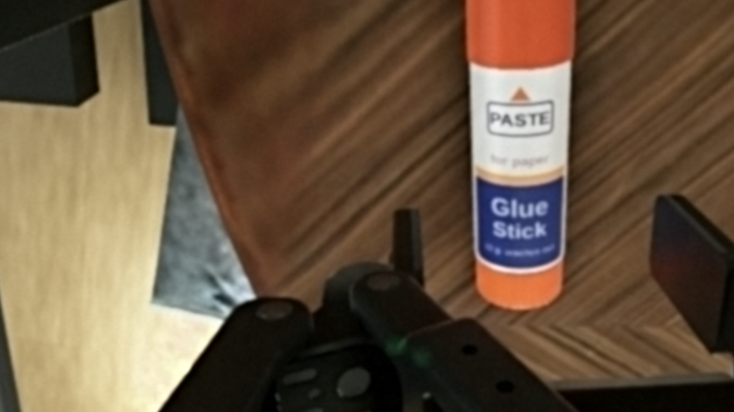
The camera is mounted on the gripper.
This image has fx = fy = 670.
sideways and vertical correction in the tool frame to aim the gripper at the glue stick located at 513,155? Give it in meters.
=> 0.003m left, 0.015m up
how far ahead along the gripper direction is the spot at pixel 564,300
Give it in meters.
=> 0.045m
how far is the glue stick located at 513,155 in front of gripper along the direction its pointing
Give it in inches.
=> 0.6in
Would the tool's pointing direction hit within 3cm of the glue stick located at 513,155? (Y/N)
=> Y
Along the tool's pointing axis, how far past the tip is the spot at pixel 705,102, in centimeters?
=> 4.2cm
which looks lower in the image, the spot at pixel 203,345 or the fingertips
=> the spot at pixel 203,345
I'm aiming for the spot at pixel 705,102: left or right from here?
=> right
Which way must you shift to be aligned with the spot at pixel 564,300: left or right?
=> right
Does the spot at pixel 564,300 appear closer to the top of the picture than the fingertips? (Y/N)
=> N
